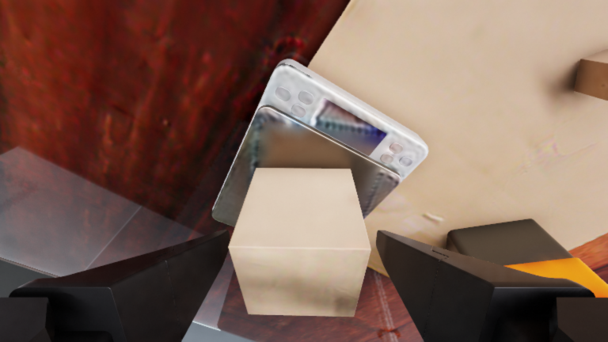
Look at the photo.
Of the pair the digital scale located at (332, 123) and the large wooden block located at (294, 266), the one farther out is the digital scale.
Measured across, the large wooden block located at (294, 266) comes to 5.9 cm.
